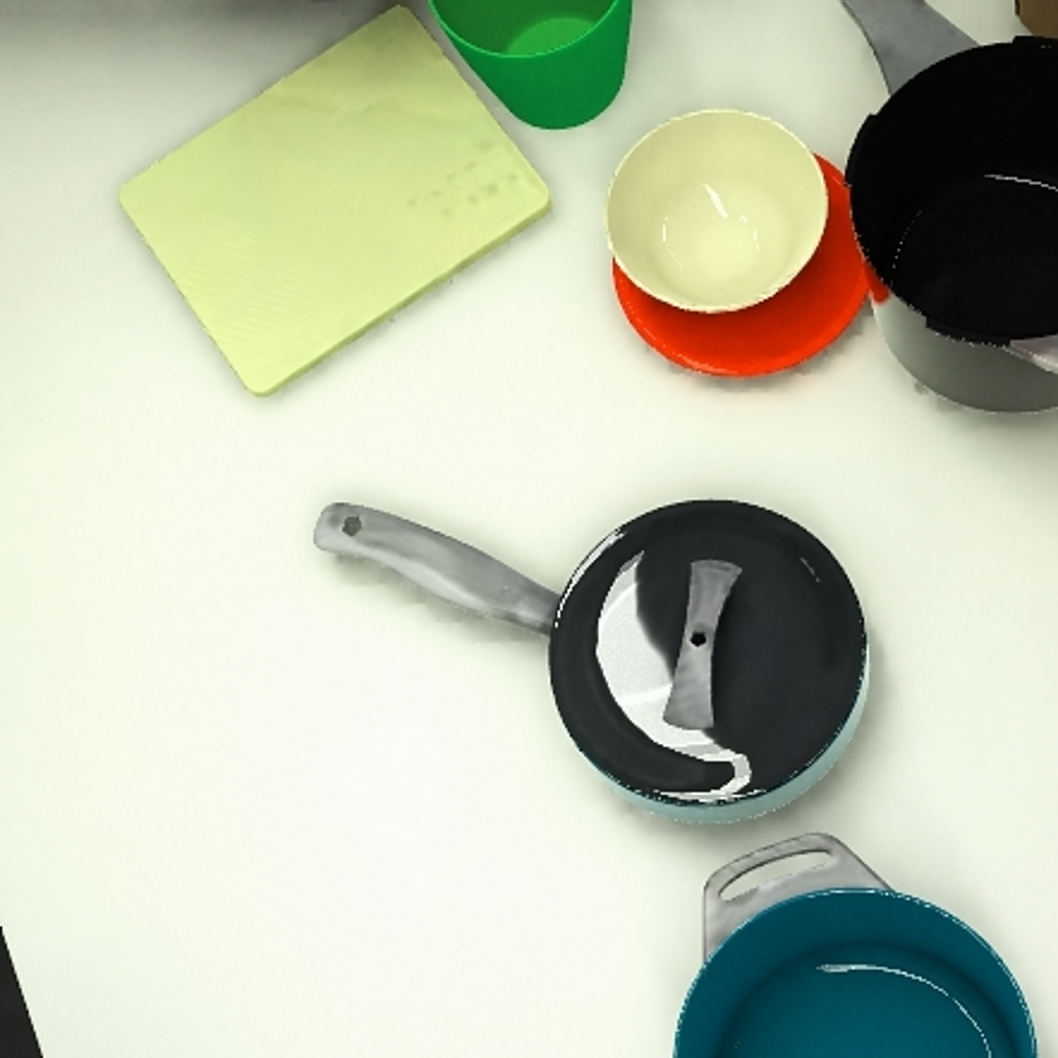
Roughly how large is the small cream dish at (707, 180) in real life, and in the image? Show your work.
Actual size ≈ 8.2 cm
Edge pixels: (638, 287), (792, 133)
Apparent size = √((792 − 638)² + (287 − 133)²) = 218 px
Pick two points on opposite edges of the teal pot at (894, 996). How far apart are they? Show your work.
Actual size ≈ 11.4 cm
Edge pixels: (675, 1029), (1033, 1029)
Apparent size = 1033 − 675 = 358 px
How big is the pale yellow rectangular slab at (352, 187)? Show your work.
Actual size ≈ 13.9 cm
Edge pixels: (184, 298), (481, 103)
Apparent size = √((481 − 184)² + (298 − 103)²) = 355 px
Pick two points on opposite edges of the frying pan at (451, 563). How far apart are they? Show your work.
Actual size ≈ 2.3 cm
Edge pixels: (427, 593), (451, 536)
Apparent size = √((451 − 427)² + (593 − 536)²) = 62 px
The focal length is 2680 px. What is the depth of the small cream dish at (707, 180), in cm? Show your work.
Distance = focal length × actual size ÷ apparent size = 2680 × 8.2 ÷ 218 = 100.8 cm
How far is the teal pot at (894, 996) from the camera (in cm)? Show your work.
Distance = focal length × actual size ÷ apparent size = 2680 × 11.4 ÷ 358 = 85.3 cm
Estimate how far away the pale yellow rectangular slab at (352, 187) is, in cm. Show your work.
Distance = focal length × actual size ÷ apparent size = 2680 × 13.9 ÷ 355 = 104.9 cm
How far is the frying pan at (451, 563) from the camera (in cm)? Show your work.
Distance = focal length × actual size ÷ apparent size = 2680 × 2.3 ÷ 62 = 99.4 cm
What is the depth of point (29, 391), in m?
1.045
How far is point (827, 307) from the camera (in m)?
1.002
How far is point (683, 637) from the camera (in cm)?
92.2
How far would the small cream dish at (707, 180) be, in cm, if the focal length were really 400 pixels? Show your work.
Distance = focal length × actual size ÷ apparent size = 400 × 8.2 ÷ 218 = 15.0 cm
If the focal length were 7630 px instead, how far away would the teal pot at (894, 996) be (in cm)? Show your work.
Distance = focal length × actual size ÷ apparent size = 7630 × 11.4 ÷ 358 = 243.0 cm
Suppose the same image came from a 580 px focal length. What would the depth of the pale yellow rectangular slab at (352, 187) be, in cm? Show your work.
Distance = focal length × actual size ÷ apparent size = 580 × 13.9 ÷ 355 = 22.7 cm
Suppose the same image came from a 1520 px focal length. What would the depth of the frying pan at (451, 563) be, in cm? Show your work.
Distance = focal length × actual size ÷ apparent size = 1520 × 2.3 ÷ 62 = 56.4 cm
